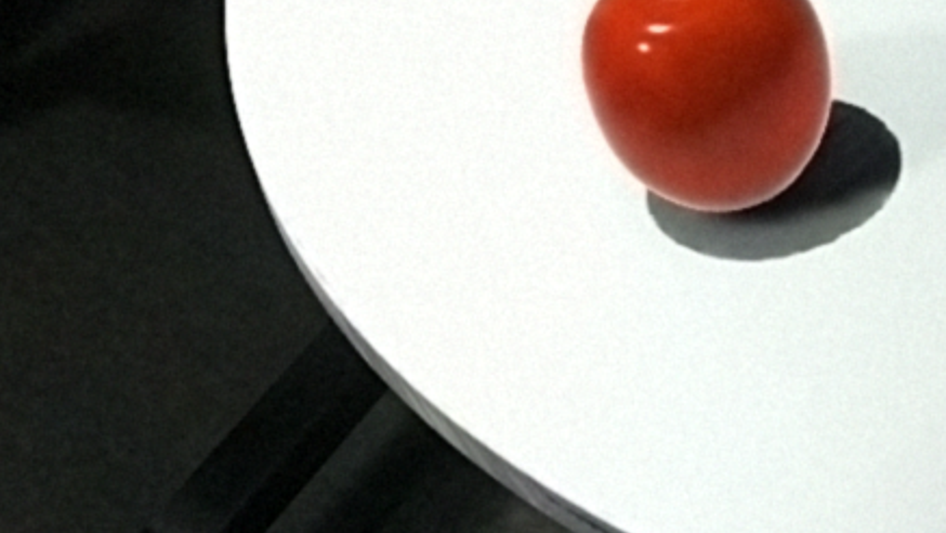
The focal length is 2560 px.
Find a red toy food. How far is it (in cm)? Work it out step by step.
Pixel: (713, 124)
Edges: (593, 117), (826, 39)
Size in pixels = sqrt((826 - 593)**2 + (117 - 39)**2) = 246 px
Actual size ~ 7.5 cm
Depth = focal length * actual size / size in pixels = 2560 * 7.5 / 246 = 78.0 cm
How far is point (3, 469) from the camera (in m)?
2.021
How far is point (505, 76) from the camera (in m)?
0.899
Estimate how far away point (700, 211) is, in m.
0.809
